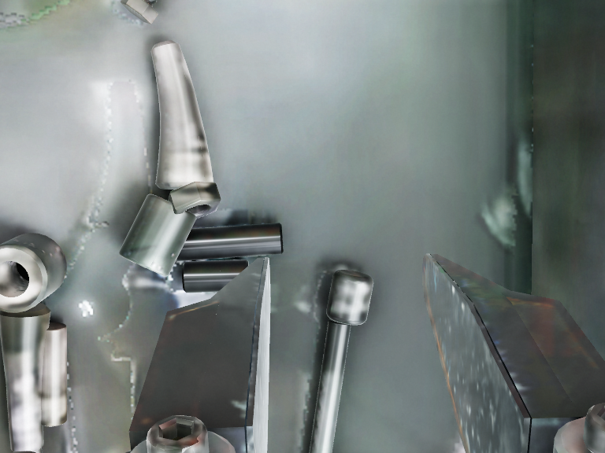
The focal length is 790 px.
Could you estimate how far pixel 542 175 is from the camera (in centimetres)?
22.0

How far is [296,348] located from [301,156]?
57 millimetres

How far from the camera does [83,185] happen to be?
226 millimetres

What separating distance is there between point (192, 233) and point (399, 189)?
0.200 ft

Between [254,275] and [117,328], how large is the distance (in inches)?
4.90

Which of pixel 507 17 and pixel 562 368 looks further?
pixel 507 17

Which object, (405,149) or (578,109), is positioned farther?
(405,149)

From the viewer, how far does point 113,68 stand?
0.730 ft

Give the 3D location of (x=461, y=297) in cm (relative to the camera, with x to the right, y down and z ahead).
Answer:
(2.1, 0.9, 10.4)

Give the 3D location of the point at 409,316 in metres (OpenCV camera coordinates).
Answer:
(0.032, 0.027, 0.234)

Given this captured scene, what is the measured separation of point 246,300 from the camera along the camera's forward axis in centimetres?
10.5

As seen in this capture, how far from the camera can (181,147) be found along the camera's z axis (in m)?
0.213

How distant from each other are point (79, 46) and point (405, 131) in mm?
95

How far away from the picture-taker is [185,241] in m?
0.221

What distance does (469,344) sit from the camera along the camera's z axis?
0.100 m

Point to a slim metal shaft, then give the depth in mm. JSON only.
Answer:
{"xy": [239, 244], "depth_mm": 221}

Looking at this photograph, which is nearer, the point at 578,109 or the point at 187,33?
the point at 578,109

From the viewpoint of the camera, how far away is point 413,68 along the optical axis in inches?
8.86
